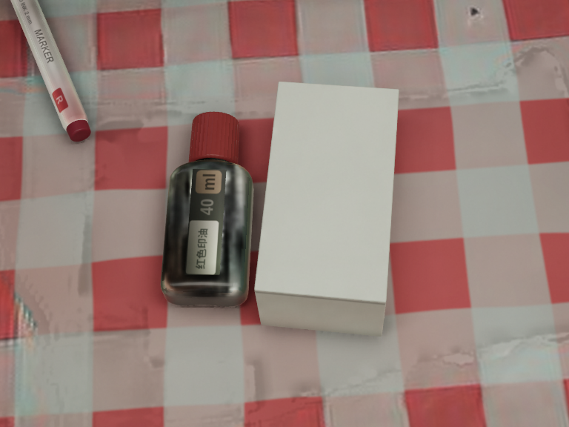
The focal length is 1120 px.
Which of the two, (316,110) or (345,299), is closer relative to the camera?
(345,299)

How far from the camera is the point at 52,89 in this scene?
0.638m

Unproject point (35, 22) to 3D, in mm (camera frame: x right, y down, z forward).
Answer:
(-145, -111, 654)

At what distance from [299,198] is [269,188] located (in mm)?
16

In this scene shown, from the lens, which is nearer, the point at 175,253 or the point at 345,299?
the point at 345,299

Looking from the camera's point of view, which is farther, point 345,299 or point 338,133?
point 338,133

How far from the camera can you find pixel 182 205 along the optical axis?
0.592 m

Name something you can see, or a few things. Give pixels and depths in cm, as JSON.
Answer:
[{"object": "black bottle", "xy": [197, 269], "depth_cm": 57.7}, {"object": "white box", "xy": [325, 150], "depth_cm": 56.8}]

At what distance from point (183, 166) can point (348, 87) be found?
98 mm

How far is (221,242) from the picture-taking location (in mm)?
582

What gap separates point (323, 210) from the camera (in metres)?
0.555

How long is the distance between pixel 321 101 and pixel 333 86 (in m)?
0.011

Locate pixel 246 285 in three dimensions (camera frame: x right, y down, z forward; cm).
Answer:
(-2.0, 3.7, 57.9)

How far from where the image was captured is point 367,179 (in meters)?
0.561

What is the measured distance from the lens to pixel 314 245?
0.548 meters

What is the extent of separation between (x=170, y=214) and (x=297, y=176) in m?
0.075

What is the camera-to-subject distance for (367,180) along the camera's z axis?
561 mm

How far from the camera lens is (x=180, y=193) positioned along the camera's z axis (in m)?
0.594
